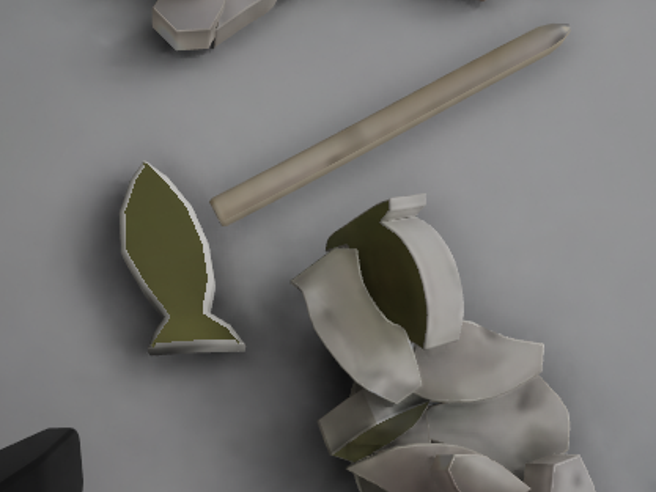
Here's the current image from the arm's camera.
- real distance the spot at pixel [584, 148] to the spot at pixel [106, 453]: 164 millimetres
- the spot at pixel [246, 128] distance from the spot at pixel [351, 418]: 93 millimetres
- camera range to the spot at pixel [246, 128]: 227 millimetres
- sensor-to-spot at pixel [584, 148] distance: 229 millimetres
